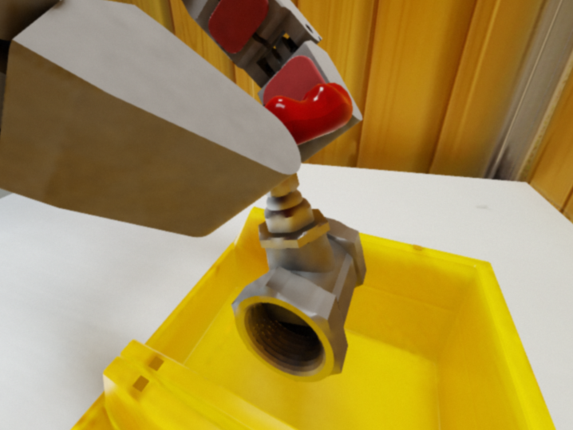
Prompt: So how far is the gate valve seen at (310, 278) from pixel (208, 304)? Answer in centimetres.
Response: about 11.9 cm

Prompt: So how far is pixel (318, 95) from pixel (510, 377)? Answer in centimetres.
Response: about 11.5 cm

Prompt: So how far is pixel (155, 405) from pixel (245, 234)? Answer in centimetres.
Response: about 12.7 cm

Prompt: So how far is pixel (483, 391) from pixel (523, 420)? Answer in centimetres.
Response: about 2.9 cm

